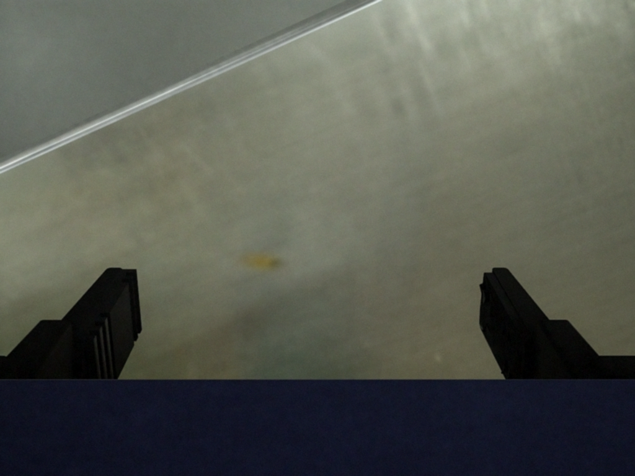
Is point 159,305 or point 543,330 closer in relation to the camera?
point 543,330

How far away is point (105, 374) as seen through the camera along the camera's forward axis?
150mm

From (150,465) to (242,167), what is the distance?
0.649ft

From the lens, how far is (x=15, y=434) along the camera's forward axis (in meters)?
0.086

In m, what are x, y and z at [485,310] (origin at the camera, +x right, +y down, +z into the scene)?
(0.040, 0.017, 0.174)

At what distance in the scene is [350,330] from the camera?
0.295m

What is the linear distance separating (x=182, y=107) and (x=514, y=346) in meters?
0.161

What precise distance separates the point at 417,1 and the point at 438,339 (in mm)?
130

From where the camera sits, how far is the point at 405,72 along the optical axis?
0.260m

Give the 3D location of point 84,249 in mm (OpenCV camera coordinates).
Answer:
(-90, 4, 284)

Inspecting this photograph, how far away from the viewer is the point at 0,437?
8.6 centimetres

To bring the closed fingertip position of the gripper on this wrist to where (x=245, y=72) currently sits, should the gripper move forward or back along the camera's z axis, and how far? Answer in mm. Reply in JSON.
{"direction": "forward", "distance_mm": 81}

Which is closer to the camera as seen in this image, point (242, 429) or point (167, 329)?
point (242, 429)

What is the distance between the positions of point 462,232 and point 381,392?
0.192 metres

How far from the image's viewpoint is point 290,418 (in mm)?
90

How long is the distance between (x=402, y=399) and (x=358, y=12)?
0.613 feet

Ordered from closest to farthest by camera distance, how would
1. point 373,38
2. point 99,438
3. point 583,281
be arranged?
point 99,438 < point 373,38 < point 583,281

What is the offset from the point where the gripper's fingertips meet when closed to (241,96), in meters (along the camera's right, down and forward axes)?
(-0.025, -0.065, 0.084)

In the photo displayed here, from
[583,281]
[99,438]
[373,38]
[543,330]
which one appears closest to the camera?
[99,438]

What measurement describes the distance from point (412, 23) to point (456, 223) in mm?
75

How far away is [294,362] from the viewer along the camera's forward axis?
300 millimetres

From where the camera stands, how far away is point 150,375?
0.303 m

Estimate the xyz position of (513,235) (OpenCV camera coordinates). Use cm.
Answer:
(7.5, -0.1, 28.1)

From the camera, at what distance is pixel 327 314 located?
0.293 m

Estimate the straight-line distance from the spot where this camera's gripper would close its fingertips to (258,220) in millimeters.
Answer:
104

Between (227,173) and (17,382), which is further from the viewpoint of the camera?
(227,173)

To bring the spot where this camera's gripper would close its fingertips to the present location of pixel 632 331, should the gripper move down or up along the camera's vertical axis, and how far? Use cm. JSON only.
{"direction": "down", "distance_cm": 2.2}
